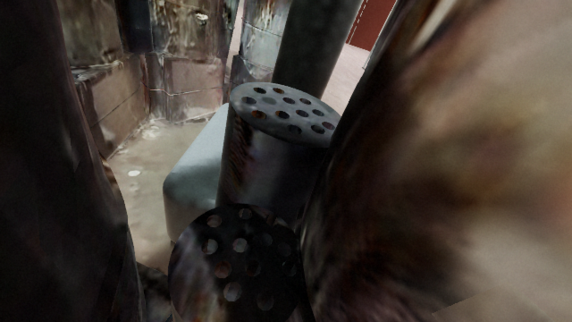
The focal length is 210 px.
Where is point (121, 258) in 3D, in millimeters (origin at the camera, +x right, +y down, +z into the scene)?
(-107, 64, 136)

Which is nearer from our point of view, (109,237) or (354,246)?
(354,246)

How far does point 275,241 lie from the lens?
0.550 ft

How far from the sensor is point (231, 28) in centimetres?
135.2

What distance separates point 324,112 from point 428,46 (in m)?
0.141

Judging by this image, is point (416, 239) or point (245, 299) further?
point (245, 299)

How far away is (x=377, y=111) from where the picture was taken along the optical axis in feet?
0.270

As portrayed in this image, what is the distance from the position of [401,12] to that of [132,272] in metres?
0.261

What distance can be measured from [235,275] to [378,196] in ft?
0.374

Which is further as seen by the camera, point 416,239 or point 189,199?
point 189,199

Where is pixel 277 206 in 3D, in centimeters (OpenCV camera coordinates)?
(-0.8, 4.1, 19.0)

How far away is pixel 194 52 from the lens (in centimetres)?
90.9

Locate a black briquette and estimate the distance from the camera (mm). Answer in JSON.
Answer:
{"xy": [211, 276], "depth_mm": 135}

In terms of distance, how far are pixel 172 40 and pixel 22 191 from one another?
1.018 meters

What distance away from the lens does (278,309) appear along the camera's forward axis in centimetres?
13.2

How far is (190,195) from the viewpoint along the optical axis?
45.6cm

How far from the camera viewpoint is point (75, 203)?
8.7cm

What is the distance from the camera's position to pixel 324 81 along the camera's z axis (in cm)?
45.4
